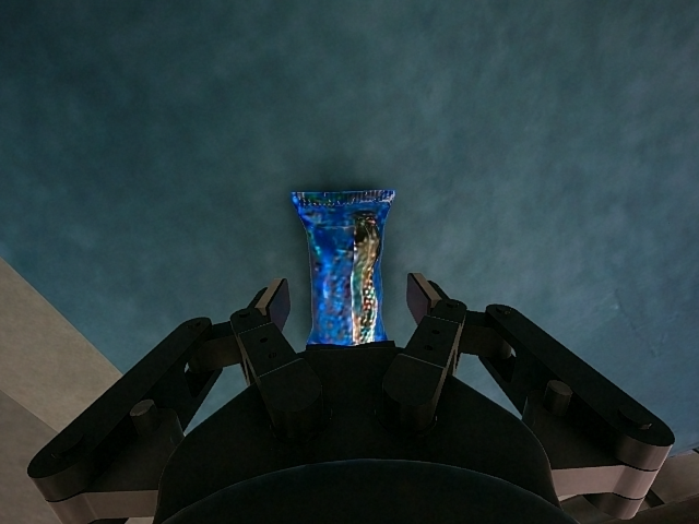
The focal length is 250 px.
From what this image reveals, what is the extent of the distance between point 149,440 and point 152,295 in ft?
0.55

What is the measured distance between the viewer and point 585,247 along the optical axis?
190mm

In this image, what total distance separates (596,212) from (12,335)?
1.87 meters

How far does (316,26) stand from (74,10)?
0.435ft

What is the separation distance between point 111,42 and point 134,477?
213 mm

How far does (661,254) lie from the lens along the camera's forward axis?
19.3cm

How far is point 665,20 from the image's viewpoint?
0.479ft

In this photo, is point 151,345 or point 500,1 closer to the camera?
point 500,1

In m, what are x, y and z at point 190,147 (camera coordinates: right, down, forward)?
(-0.102, -0.074, 0.162)

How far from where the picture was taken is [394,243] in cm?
18.6

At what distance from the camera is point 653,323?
0.698 feet

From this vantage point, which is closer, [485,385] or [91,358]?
[485,385]

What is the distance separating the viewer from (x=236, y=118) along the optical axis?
6.19 inches

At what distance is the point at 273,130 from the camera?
160 mm

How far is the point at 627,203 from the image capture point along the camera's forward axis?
0.590ft

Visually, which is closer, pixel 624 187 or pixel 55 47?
pixel 55 47

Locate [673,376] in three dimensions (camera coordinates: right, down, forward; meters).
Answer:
(0.298, 0.105, 0.232)
